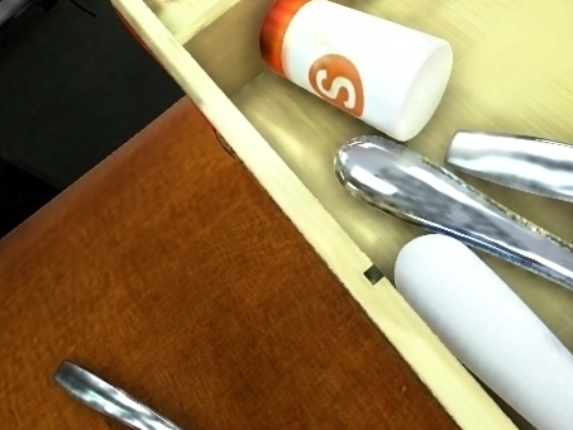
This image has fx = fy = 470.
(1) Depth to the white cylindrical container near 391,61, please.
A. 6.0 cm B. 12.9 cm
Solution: B
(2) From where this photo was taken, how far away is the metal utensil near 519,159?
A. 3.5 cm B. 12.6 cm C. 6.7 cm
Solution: B
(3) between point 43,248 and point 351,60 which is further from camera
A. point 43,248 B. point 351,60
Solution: A
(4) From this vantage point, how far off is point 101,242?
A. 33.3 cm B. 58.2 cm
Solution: A
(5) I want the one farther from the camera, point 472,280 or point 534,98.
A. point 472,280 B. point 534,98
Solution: B
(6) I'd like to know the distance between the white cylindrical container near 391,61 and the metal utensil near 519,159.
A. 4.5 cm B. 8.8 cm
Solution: A
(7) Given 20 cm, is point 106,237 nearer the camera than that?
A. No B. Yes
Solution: A
